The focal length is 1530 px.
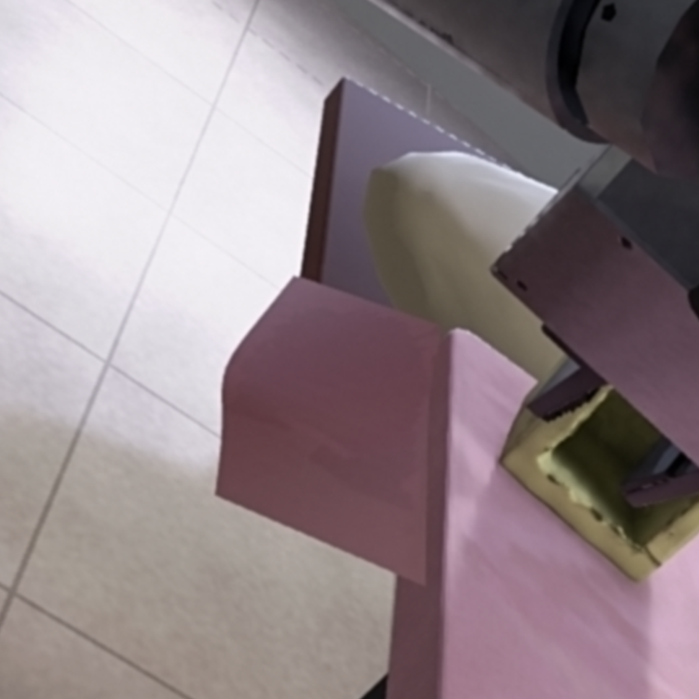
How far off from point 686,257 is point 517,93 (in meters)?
0.085

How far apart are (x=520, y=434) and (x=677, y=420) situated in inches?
6.44

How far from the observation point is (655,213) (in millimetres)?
376

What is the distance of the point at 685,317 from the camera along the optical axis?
38.5cm

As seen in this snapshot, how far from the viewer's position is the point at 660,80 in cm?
27.7

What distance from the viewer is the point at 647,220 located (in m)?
0.375

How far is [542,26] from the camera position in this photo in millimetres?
290

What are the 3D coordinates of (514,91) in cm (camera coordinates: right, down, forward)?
(3.4, -5.2, 31.2)

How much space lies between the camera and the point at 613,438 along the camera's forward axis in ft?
2.137

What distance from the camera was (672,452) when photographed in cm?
51.1

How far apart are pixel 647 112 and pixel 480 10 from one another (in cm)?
4.5

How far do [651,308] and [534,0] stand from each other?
12.4 cm

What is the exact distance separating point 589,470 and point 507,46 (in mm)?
349

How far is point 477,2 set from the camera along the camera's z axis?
30.4 centimetres

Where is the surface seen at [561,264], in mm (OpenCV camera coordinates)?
(57, -23, 412)

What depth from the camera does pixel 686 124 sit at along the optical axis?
28.8cm

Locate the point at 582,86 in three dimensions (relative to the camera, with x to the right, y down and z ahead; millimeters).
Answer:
(44, -50, 290)

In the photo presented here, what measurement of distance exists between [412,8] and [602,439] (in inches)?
14.05
